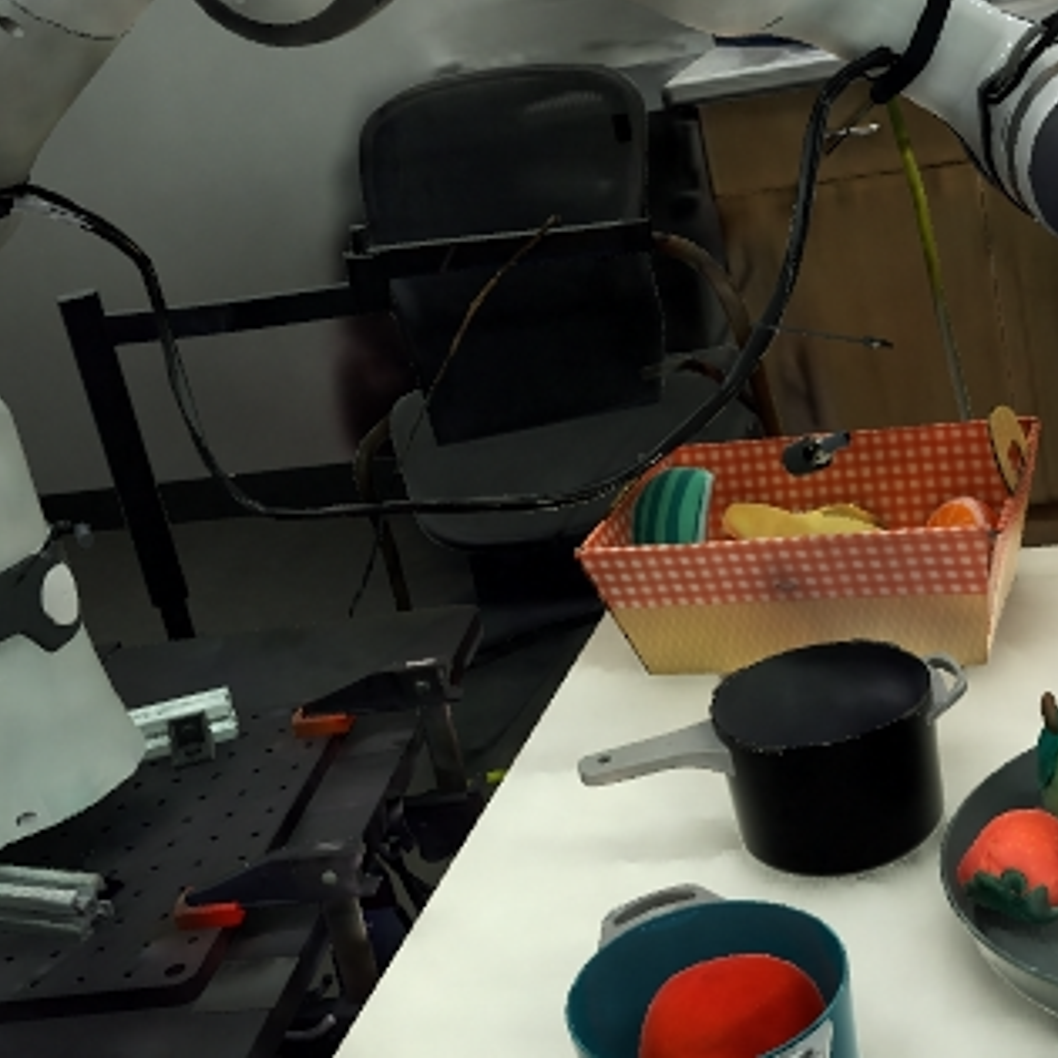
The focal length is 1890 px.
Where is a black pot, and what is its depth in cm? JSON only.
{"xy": [831, 804], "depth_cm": 92.3}
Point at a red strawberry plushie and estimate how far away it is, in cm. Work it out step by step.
Location: (1036, 841)
Endpoints: (1002, 913), (1042, 809)
Apparent size = sqrt((1042 - 1002)^2 + (913 - 809)^2) = 111 px
Physical size ≈ 5.0 cm
Distance = focal length * physical size / apparent size = 1890 * 5.0 / 111 = 85.1 cm
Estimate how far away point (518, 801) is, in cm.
108.9
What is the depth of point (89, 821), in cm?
110.9
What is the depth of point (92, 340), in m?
1.45
